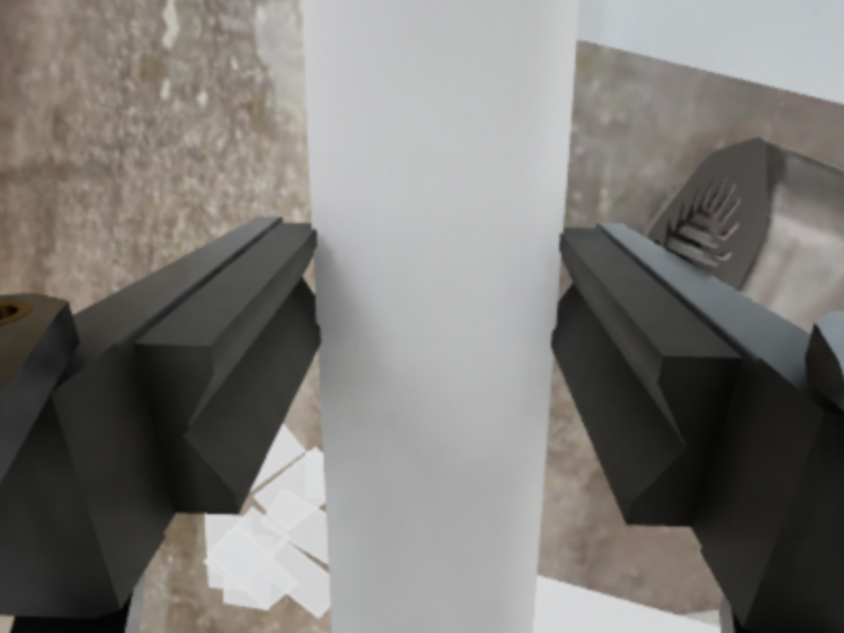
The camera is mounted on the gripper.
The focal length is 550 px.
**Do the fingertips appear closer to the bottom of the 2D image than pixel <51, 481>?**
No.

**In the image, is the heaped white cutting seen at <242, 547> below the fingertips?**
Yes.

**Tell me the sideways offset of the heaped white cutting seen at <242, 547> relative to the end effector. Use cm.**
Estimate: 9.5cm left.

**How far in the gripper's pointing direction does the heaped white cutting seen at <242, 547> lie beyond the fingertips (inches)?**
3.8in forward.

